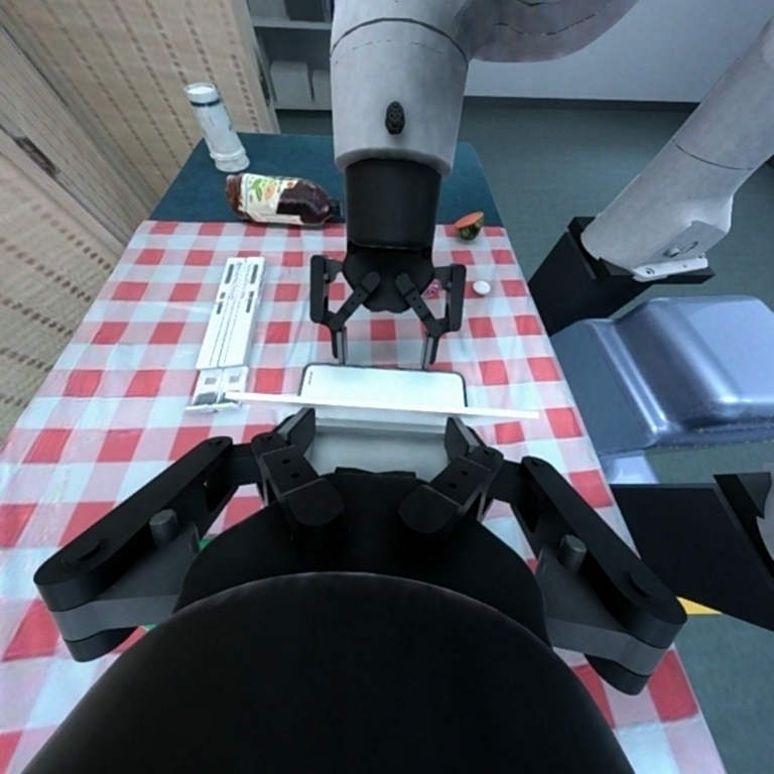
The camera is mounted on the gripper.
Q: Looking down the gripper's axis, how far ahead of the tips is the white folding stand @ 225,366?
A: 6.3 inches.
Q: In the wrist image, what vertical offset does the white folding stand @ 225,366 have from the end effector's pointing axis?
A: 0.3 inches up.
Q: Is the target, the white folding stand @ 225,366, left or right of where the fingers are?
A: Left.
Q: Can you tell how far the spot at 367,295 is from the camera?
A: 8.0 inches.
Q: The spot at 367,295 is on the left or the right of the end effector?
A: Left.
Q: How far in front of the end effector tip, along its axis, is the spot at 500,357?
A: 8.0 inches.
Q: Would lining up on the spot at 26,595 mean heading right?
A: No.
